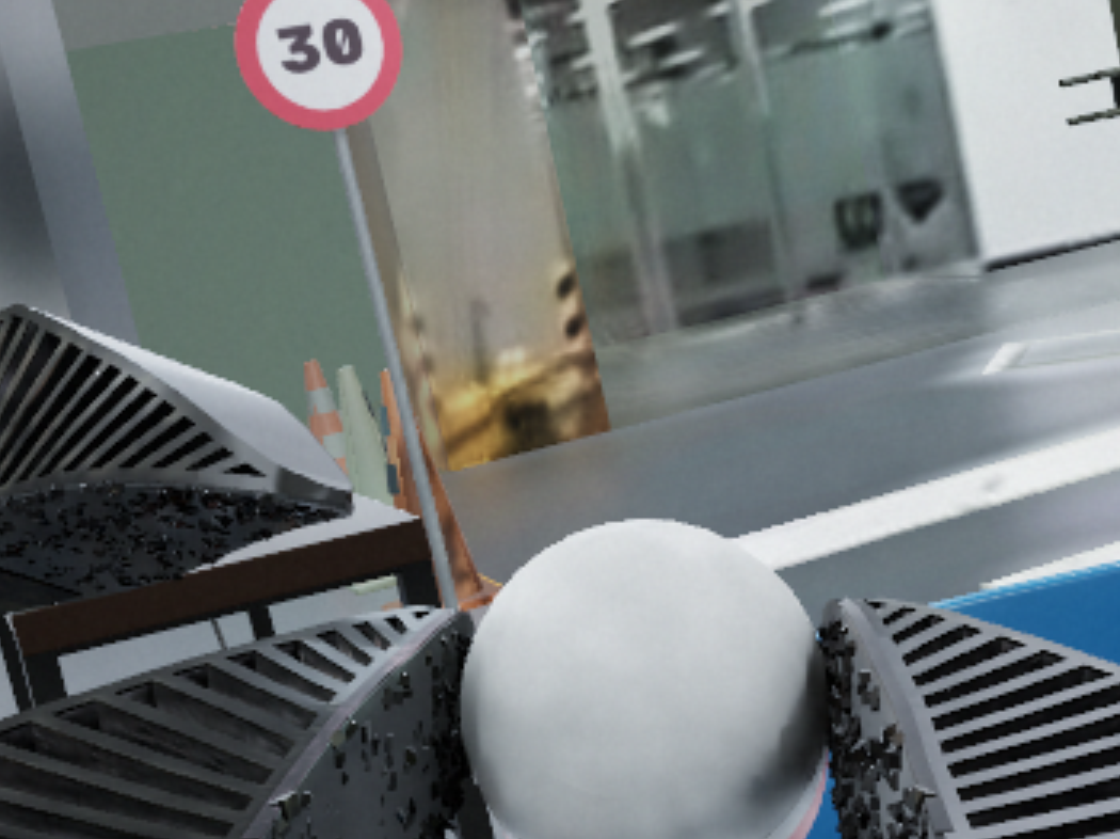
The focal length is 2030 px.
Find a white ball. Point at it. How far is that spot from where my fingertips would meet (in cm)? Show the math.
Where the fingertips would meet: pixel (653, 665), depth ≈ 15.5 cm
White ball: pixel (638, 693), depth ≈ 13.5 cm
Ahead = object depth - fingertip depth = 13.5 - 15.5 = -2.0 cm
Right of the fingertips ≈ 0.0 cm
Down from the fingertips ≈ 0.0 cm
Distance = √(ahead² + right² + down²) = √((-2.0)² + 0.0² + 0.0²) = 2.0 cm
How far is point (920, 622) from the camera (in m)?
0.140
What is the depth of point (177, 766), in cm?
11.6
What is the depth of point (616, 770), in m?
0.135
